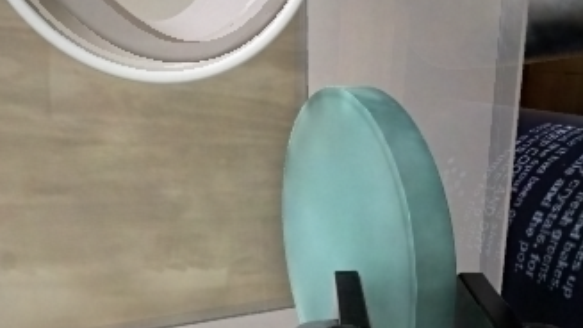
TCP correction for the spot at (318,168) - Left 25 millimetres, then up 29 millimetres.
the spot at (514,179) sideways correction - Right 34 millimetres.
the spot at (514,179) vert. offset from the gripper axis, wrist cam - Up 34 millimetres.
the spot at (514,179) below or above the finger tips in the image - Above.
